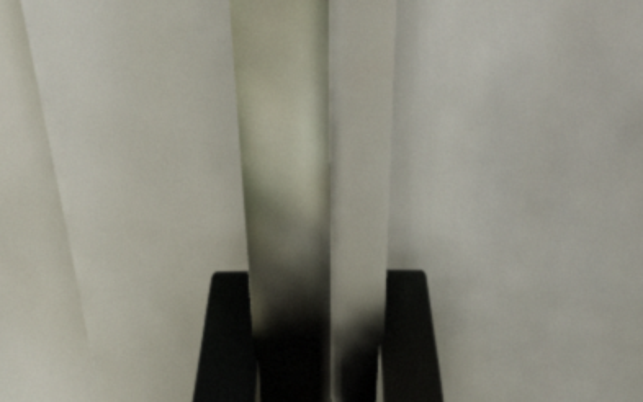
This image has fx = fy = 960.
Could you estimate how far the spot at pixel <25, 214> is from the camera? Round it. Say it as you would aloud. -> Twenty-two centimetres.
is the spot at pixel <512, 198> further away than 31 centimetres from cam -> Nope.
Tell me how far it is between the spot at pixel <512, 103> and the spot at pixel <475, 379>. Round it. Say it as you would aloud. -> Five centimetres.
